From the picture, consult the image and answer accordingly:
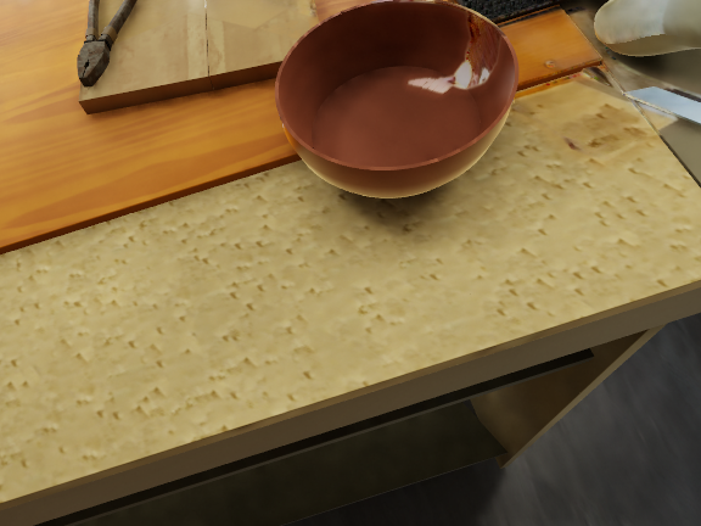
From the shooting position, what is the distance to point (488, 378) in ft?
1.648

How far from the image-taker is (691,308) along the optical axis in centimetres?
50.4

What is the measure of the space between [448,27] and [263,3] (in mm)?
203

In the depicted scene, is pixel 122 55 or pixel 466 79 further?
pixel 122 55

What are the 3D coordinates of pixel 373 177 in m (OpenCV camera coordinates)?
(0.016, -0.063, 0.419)

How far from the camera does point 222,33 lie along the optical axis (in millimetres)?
565

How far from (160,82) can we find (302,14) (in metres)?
0.159

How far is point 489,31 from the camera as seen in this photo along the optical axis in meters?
0.474

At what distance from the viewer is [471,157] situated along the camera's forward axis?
0.432 m

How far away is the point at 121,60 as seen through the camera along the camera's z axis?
55.9 cm

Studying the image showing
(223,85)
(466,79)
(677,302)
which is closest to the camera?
(677,302)

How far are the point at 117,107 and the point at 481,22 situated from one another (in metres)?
0.352

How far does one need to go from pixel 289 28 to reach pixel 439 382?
368 millimetres

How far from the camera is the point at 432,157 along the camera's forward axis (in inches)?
19.02

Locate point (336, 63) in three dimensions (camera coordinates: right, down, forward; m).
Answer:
(-0.013, -0.183, 0.521)

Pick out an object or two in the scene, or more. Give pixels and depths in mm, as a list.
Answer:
- reddish-brown bowl (403, 122): 506 mm
- pliers (97, 57): 545 mm

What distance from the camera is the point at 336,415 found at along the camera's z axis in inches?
18.12

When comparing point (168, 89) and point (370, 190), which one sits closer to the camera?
point (370, 190)
